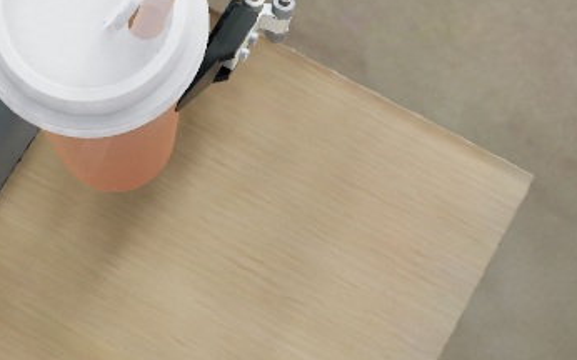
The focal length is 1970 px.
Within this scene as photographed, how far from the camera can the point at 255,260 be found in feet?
3.064

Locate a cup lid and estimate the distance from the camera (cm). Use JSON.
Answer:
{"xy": [57, 15], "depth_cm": 75.5}

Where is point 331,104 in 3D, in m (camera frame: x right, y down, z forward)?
(0.020, -0.037, 0.956)

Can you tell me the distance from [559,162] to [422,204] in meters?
0.796

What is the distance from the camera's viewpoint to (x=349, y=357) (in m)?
0.923

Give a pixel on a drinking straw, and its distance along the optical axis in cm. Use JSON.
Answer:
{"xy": [147, 24], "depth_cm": 74.6}

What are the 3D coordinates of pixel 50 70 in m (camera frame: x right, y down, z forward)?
(-0.091, -0.042, 0.751)

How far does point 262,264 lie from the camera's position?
36.76 inches

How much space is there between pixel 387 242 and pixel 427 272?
2.3 cm

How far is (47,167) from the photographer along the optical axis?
94.3 cm

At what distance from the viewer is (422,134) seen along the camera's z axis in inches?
37.52

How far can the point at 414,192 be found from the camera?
3.101 ft

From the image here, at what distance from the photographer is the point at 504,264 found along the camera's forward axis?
1.696 metres

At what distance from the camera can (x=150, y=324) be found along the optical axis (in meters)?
0.924
